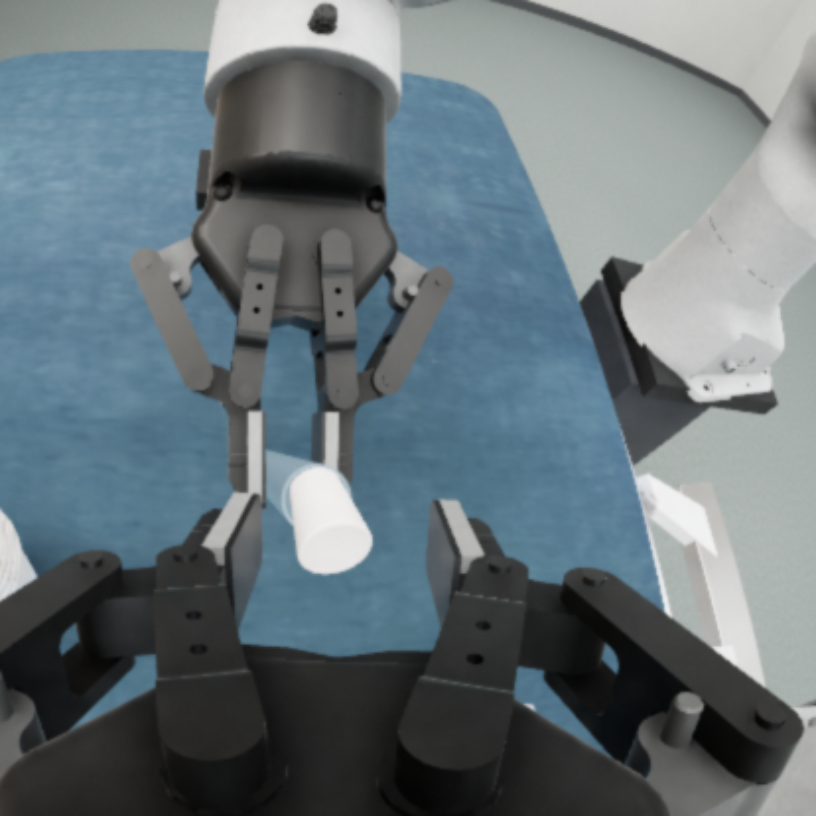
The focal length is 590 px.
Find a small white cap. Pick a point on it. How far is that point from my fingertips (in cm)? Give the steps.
Where the fingertips would meet: at (344, 537), depth: about 15.4 cm
Small white cap: at (328, 505), depth: about 15.5 cm
Forward = object depth - fingertip depth = 15.5 - 15.4 = 0.1 cm
Right of the fingertips: about -0.4 cm
Down from the fingertips: about -0.8 cm
Straight-line distance = sqrt(forward^2 + right^2 + down^2) = sqrt(0.1^2 + (-0.4)^2 + (-0.8)^2) = 0.9 cm
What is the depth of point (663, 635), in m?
0.087
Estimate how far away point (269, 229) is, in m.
0.211
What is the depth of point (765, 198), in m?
0.387
